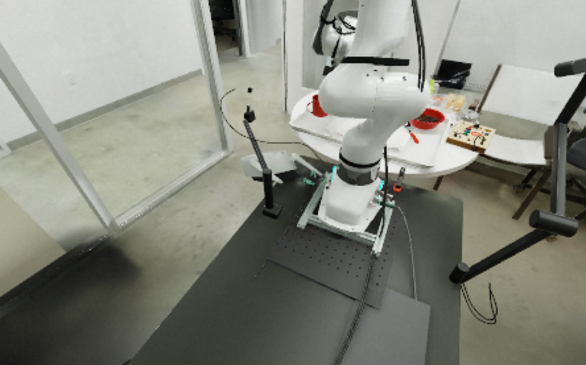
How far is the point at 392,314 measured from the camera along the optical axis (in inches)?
24.91

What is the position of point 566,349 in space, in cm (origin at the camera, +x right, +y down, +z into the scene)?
(122.3, 75.0, 125.9)

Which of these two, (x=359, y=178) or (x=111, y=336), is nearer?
(x=359, y=178)

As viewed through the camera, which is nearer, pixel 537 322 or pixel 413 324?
pixel 413 324

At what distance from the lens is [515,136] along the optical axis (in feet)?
6.85

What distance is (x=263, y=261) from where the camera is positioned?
2.436 ft

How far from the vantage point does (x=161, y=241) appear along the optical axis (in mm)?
1697

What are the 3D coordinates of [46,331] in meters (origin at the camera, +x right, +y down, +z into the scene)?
(-1.194, 0.722, 1.296)

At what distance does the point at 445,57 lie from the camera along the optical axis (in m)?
2.04

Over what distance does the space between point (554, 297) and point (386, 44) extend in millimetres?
1691

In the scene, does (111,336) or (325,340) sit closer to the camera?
(325,340)

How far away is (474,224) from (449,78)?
1095 mm

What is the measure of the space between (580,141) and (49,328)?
3.05 metres

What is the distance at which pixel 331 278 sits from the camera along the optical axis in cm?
69.5

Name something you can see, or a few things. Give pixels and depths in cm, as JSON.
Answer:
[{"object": "red bowl", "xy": [420, 125], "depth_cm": 124.5}, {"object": "white tray", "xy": [420, 152], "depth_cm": 114.1}, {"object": "wooden busy board", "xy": [459, 139], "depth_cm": 117.1}]

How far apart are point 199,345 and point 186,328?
0.170ft

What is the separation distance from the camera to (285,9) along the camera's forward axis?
237.6 cm

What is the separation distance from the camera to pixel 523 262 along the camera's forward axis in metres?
1.59
